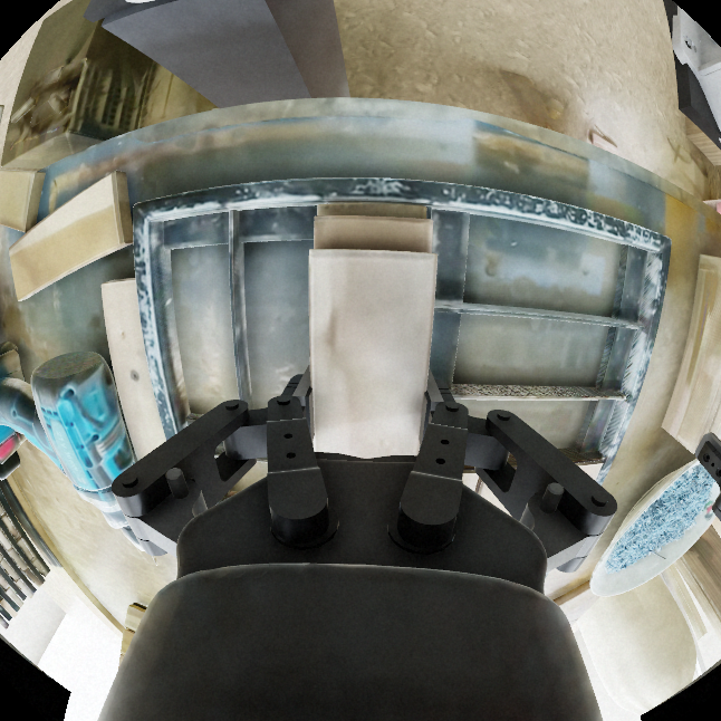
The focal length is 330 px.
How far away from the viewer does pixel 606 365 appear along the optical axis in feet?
0.557

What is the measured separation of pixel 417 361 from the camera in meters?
0.124

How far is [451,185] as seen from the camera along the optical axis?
130mm

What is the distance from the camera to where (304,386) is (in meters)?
0.131

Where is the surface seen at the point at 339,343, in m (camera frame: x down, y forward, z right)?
(-0.007, 0.123, -0.008)

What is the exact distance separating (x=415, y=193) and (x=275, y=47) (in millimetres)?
225

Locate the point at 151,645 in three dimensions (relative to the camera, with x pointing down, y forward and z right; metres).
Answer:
(0.031, 0.021, -0.023)

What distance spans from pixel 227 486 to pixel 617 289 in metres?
0.230

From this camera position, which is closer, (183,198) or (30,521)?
(183,198)

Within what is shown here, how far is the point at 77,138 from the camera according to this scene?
52.4 cm

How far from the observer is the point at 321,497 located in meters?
0.062

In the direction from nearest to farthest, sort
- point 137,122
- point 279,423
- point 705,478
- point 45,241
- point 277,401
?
point 279,423 < point 277,401 < point 45,241 < point 705,478 < point 137,122

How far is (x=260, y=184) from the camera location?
132 mm

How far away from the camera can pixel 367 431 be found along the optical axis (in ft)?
0.443

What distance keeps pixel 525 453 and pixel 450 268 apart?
10.0cm

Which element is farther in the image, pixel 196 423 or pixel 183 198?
pixel 183 198

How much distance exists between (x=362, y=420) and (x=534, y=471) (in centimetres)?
7.1
